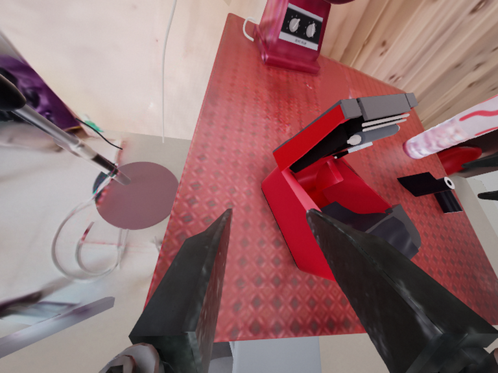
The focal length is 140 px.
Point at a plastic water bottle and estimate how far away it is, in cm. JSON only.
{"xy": [420, 146], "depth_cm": 37.6}
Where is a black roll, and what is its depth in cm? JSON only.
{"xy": [428, 184], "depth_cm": 31.8}
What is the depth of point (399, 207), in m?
0.174
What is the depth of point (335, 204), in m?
0.220
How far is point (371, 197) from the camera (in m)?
0.193
